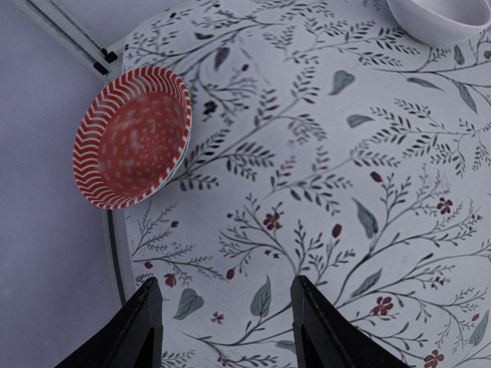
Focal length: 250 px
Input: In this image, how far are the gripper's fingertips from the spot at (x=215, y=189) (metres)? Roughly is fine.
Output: 0.11 metres
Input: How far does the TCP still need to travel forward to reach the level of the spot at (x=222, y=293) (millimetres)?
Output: 52 millimetres
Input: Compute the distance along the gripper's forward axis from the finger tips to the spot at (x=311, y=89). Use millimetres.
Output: 146 millimetres
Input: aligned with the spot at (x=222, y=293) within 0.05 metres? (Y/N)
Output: N
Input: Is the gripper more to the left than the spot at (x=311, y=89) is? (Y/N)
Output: Y
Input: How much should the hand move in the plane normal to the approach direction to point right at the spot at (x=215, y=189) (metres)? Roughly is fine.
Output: left: 0.01 metres, then down: 0.02 metres
